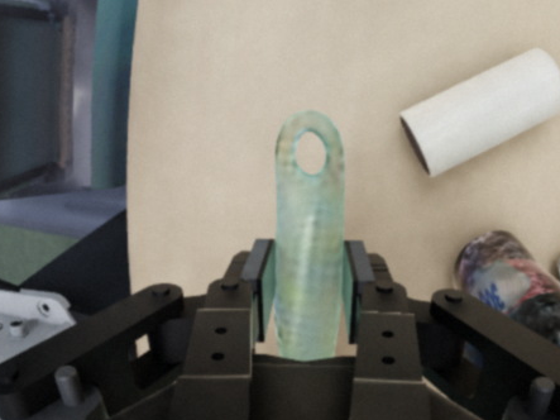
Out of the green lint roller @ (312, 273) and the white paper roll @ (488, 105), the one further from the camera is the white paper roll.
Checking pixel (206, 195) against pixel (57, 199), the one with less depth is pixel (206, 195).
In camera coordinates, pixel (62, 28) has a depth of 406 millimetres.
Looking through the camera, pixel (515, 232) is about 273 millimetres away.
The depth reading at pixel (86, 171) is 485 millimetres.
